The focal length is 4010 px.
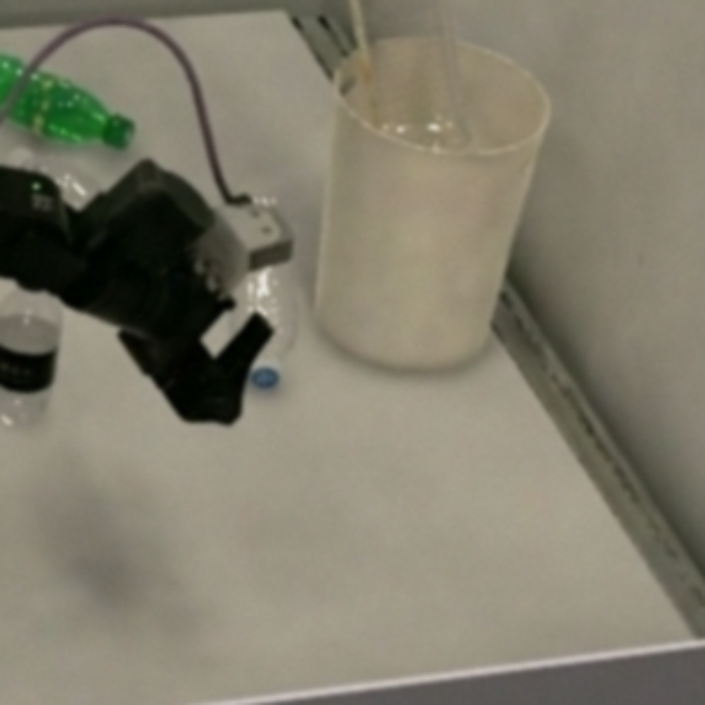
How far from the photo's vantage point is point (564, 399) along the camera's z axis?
363.4cm

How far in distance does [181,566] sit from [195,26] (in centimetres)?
88.4

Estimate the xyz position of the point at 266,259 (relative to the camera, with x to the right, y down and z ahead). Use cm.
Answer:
(-6.6, -7.1, 306.1)

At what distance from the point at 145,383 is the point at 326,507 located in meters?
0.220

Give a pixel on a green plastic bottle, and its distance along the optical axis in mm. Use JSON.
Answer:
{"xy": [42, 101], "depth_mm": 3799}

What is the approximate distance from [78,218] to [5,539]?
1.348 feet

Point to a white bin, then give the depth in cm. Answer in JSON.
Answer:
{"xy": [410, 204], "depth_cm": 349.0}

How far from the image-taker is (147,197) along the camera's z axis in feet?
9.750

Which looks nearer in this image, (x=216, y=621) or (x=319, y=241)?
(x=216, y=621)

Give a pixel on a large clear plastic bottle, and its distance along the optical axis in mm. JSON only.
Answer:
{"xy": [422, 65], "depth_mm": 3490}

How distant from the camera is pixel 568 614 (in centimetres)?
335.2

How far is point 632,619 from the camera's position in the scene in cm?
336.0

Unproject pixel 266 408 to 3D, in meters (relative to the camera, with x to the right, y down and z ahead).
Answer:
(-0.076, 0.049, 3.529)

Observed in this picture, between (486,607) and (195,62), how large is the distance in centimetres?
86.3

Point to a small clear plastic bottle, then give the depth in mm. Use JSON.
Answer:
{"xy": [12, 346], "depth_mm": 3391}

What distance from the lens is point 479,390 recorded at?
11.809 ft

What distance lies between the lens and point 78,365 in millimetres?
3542

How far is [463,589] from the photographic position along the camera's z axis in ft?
11.021

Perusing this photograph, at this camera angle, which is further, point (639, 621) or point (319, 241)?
point (319, 241)

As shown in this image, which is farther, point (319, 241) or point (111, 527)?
point (319, 241)

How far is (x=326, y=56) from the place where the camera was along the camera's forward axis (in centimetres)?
407.1
